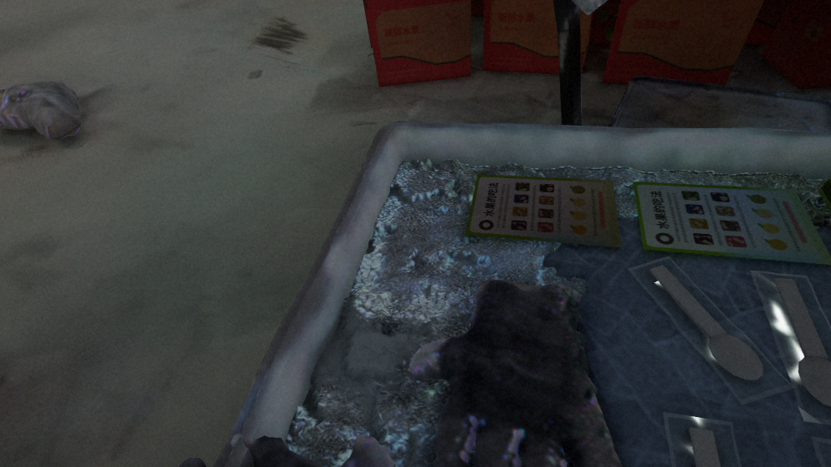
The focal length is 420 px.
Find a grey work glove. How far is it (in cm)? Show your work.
Location: (523, 397)
Opposite edges: (436, 426), (595, 386)
Apparent size = sqrt((595 - 436)^2 + (426 - 386)^2) = 164 px
Physical size: about 10.0 cm
Depth = focal length * physical size / apparent size = 420 * 10.0 / 164 = 25.6 cm
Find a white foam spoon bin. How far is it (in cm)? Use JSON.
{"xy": [551, 151], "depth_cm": 43.2}
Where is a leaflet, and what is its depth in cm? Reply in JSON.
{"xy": [683, 213], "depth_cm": 36.5}
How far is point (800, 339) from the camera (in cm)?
27.5
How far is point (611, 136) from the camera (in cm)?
40.9
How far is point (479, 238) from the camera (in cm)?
38.6
